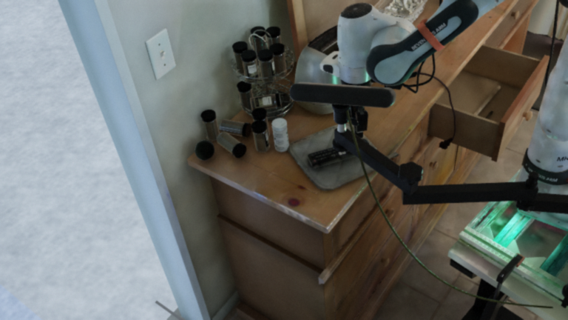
Which is the more faraway one, the surface at <531, 259> or the spice rack at <285, 99>?

the spice rack at <285, 99>

Which is the more faraway one, the white canister at <281, 136> or the surface at <359, 155>?

the white canister at <281, 136>

Which is the more faraway one, the surface at <177, 113> or the surface at <407, 43>?

the surface at <177, 113>

Which is the more faraway one, the upright spice jar at <213, 132> or the surface at <191, 270>?

the surface at <191, 270>

What's the depth of the surface at <302, 107> in this frame in metres?

1.75 m

In three-dimensional space, how far apart are the spice rack at <285, 99> and the white canister at <281, 136> in metres?

0.22 m

the camera and the surface at <196, 96> more than 2.8 m apart? Return a boolean.

false

